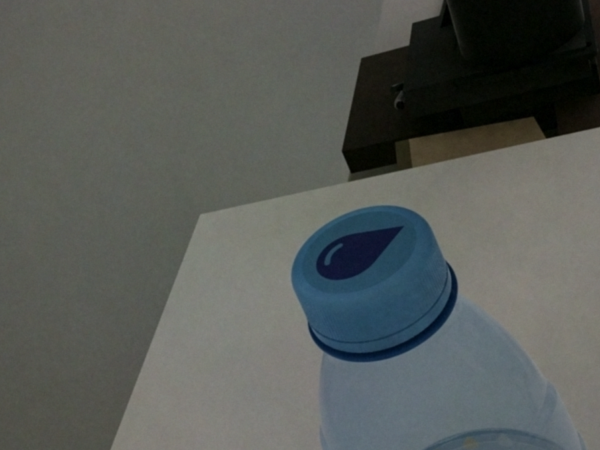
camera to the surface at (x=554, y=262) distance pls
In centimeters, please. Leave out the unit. 39.2
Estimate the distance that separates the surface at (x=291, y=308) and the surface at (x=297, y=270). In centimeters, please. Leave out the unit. 25.3
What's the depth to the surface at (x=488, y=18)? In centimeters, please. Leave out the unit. 48.8
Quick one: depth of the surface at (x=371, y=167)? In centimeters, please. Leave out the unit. 57.4
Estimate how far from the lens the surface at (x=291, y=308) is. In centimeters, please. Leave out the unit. 43.4
